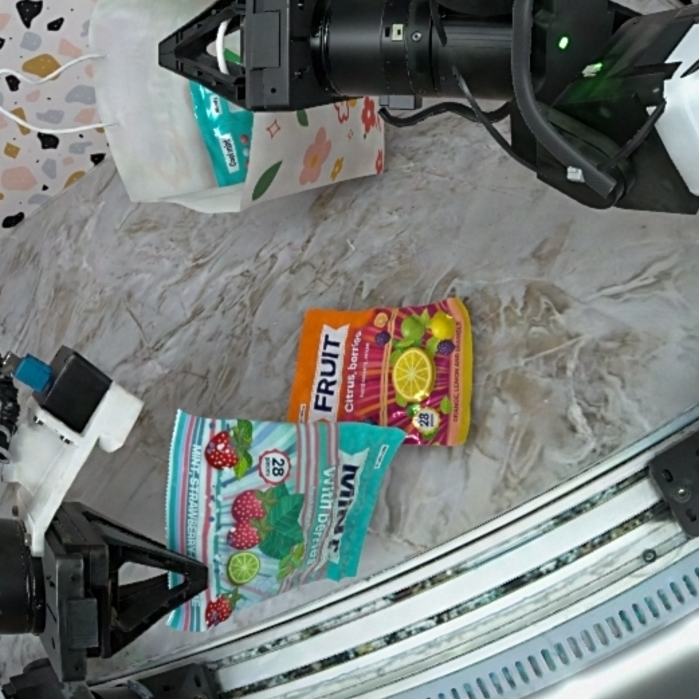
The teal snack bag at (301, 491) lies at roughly 34.8 cm from the camera.
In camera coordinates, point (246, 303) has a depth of 62.8 cm.
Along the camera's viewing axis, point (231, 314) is 63.0 cm out.
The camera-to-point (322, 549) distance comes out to 37.5 cm.
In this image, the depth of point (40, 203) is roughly 92.0 cm.
